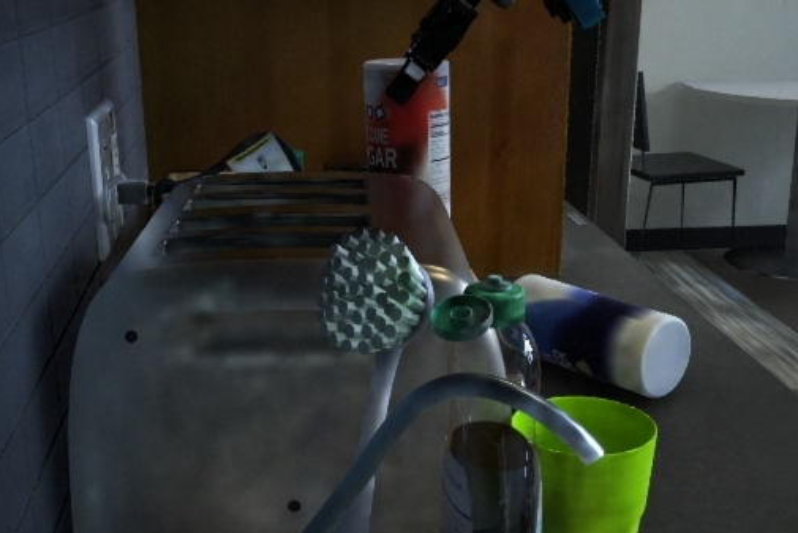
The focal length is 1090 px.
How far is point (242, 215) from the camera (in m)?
0.744
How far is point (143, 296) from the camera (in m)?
0.619
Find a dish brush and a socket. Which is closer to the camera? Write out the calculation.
Dish brush: pixel (384, 301), depth: about 52.3 cm
Socket: pixel (106, 170), depth: about 87.3 cm
Comparison: 52.3 < 87.3
Closer to the camera: dish brush
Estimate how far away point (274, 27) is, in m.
1.208
